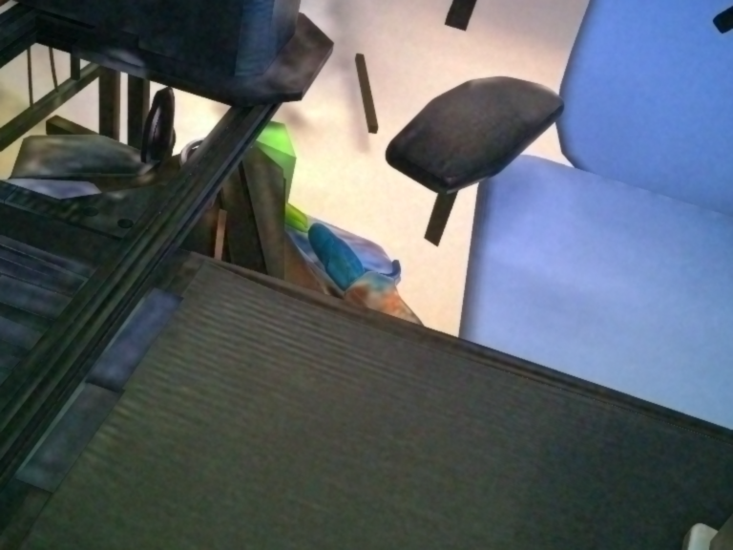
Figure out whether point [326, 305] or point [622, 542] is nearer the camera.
Point [622, 542].
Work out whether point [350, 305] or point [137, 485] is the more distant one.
Point [350, 305].
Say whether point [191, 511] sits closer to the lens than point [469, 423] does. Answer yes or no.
Yes.
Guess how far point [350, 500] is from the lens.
~37.4 centimeters.
